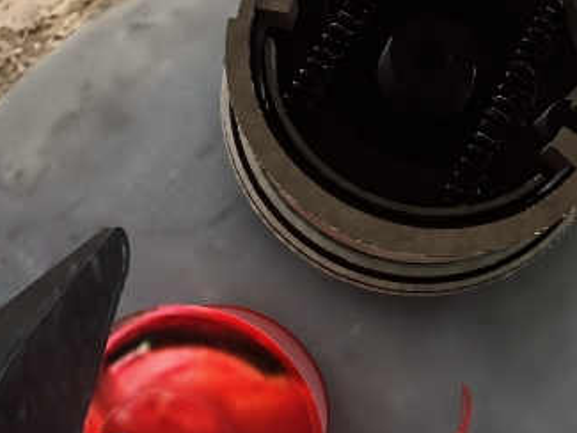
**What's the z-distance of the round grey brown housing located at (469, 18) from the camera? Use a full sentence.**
The distance from the camera to the round grey brown housing located at (469, 18) is 21.5 cm.

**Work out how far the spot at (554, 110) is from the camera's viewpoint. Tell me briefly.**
The spot at (554, 110) is at a depth of 16.8 cm.

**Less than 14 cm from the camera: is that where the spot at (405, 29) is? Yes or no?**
No

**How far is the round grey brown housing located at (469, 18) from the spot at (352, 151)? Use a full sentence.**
The round grey brown housing located at (469, 18) and the spot at (352, 151) sit about 8.2 cm from each other.

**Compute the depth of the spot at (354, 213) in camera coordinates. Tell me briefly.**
The depth of the spot at (354, 213) is 16.4 cm.

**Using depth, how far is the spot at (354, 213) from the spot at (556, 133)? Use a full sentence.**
The spot at (556, 133) lies at a distance from the spot at (354, 213) of about 6.6 cm.

